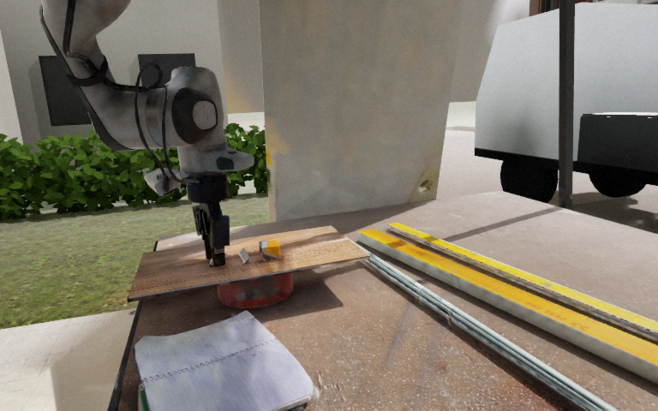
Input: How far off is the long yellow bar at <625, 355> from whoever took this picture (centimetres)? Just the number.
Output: 60.5
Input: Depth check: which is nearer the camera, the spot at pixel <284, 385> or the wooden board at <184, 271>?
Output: spot at pixel <284, 385>
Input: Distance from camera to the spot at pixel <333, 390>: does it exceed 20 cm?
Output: Yep
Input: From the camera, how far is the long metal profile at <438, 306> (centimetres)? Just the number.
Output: 80.3
